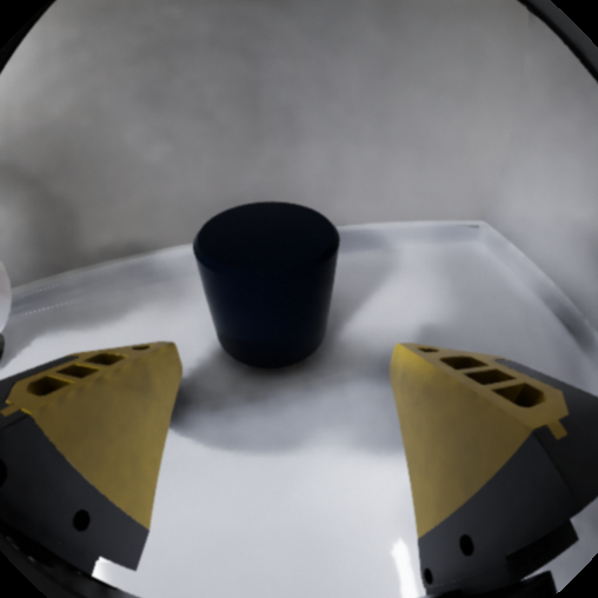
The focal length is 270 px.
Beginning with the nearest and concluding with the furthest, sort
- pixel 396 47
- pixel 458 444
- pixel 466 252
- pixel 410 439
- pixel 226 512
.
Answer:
pixel 458 444, pixel 410 439, pixel 396 47, pixel 226 512, pixel 466 252

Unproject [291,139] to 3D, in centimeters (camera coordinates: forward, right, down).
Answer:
(12.7, -0.4, -8.5)

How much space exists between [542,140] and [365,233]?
0.169 m

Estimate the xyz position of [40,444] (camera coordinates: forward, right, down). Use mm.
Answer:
(27, -47, 26)

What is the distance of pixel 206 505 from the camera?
0.128m

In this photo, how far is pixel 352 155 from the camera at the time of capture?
141 millimetres

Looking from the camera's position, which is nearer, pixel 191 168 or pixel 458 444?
pixel 458 444

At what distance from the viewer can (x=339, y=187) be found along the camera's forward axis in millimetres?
154

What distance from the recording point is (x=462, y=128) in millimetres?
138

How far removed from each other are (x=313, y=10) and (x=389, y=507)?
28.5 cm

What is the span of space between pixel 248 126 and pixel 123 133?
0.217 ft

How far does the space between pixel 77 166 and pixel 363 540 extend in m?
0.286

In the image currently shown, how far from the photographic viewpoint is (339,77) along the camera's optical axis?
106 millimetres

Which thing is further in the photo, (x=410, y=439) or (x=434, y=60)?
(x=434, y=60)

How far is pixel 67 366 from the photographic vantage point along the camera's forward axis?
0.051 meters

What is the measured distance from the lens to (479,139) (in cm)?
14.5

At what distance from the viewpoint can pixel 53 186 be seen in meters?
0.097
